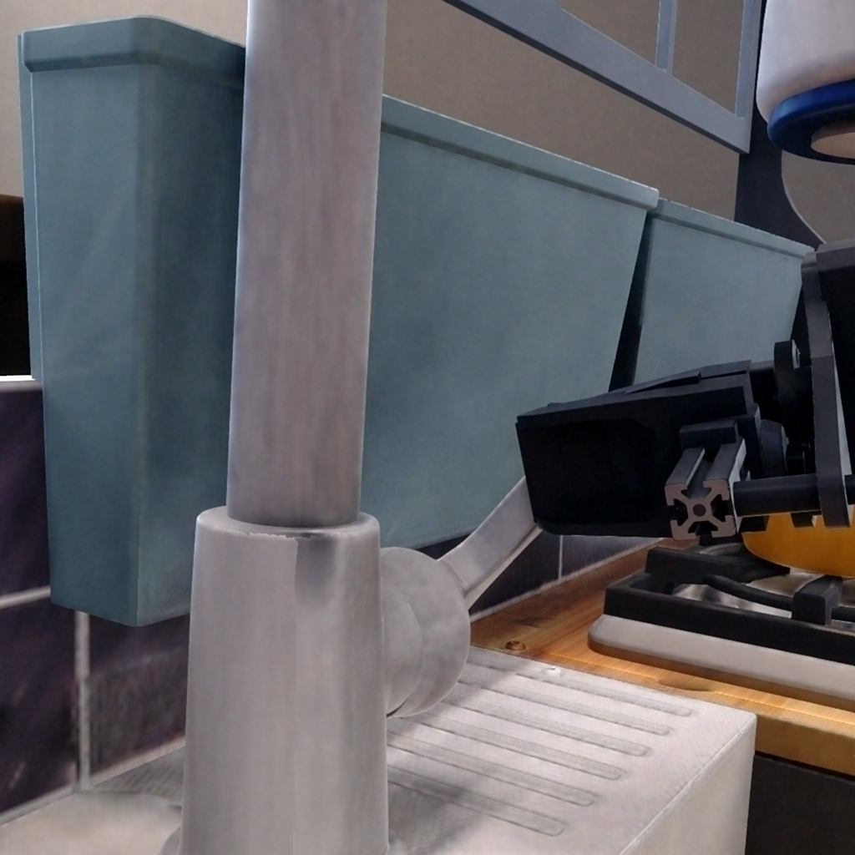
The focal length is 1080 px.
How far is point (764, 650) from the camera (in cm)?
34.8
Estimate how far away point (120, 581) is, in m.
0.223
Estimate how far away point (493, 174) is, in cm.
29.9
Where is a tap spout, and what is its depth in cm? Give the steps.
Location: (270, 430)
Edges: (237, 259), (373, 265)
Apparent size = sqrt((373 - 237)^2 + (265 - 259)^2) = 136 px
Real size ≈ 2.5 cm
Distance = focal length * real size / apparent size = 1080 * 2.5 / 136 = 19.9 cm
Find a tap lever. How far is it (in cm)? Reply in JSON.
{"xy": [483, 558], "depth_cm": 24.4}
